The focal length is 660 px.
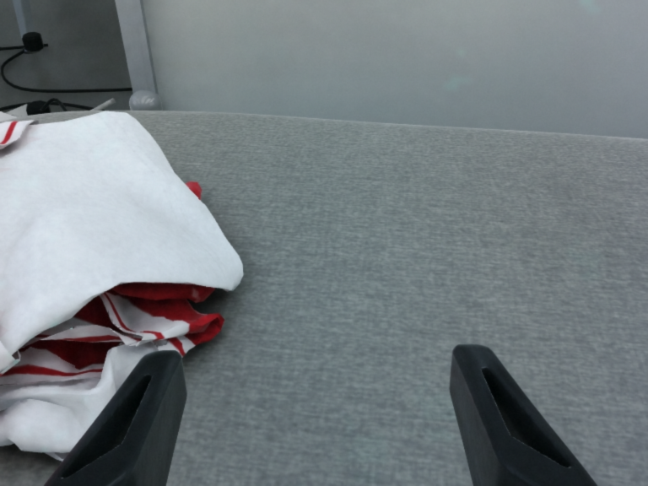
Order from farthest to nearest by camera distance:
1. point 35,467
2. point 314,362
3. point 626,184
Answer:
1. point 626,184
2. point 314,362
3. point 35,467

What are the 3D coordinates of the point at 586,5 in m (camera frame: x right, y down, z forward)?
(0.229, -0.207, 0.570)

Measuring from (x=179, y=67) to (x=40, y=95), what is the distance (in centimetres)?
67.2

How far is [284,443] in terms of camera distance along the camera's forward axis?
0.738 feet

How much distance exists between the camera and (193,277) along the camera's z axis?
0.24m

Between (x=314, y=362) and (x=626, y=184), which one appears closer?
(x=314, y=362)

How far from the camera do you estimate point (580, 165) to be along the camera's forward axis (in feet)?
1.24

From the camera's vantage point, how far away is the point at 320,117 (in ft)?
2.28

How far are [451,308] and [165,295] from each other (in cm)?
11.6

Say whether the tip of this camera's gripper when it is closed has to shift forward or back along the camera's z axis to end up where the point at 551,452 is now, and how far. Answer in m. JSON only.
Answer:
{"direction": "back", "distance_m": 0.019}

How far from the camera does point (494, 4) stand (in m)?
0.59

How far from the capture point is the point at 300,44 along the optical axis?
0.65m

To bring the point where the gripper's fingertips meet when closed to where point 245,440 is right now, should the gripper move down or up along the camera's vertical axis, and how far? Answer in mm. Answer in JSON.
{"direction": "down", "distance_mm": 52}

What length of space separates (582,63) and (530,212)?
33.8 centimetres

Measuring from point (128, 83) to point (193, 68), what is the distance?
0.65 metres

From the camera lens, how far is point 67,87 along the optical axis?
1.27 m

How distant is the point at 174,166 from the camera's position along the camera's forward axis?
0.38 m

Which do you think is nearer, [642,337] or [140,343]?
[140,343]

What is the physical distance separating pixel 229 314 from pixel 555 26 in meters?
0.46

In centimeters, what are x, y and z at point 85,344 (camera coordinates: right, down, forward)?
(-9.0, 3.8, 24.8)

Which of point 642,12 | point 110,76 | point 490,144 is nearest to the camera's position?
point 490,144

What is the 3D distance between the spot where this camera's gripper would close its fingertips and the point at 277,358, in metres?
0.16

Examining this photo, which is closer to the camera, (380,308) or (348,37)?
(380,308)

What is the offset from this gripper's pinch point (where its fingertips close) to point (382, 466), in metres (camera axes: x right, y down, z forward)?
(0.019, 0.058, 0.124)

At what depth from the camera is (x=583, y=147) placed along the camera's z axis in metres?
0.41

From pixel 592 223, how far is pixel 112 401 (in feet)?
0.95

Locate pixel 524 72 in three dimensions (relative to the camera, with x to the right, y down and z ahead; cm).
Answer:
(18.9, -16.1, 61.9)
